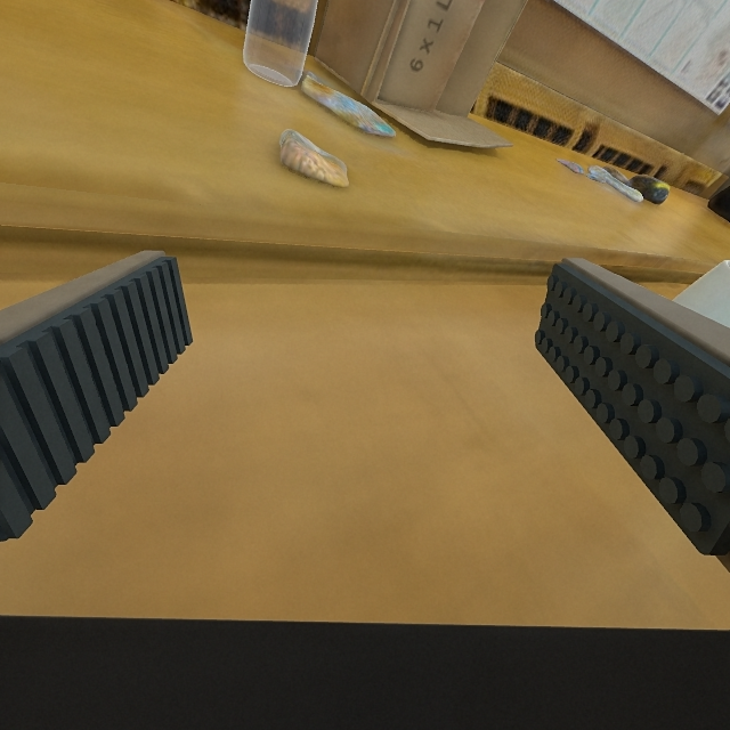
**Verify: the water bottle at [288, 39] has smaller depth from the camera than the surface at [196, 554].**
No.

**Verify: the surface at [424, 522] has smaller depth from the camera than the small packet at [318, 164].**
Yes.

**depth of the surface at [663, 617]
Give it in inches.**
9.1 inches.

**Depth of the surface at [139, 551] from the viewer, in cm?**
15.9 centimetres.

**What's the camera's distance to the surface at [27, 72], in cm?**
26.0 centimetres.

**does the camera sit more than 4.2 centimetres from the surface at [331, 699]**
No.

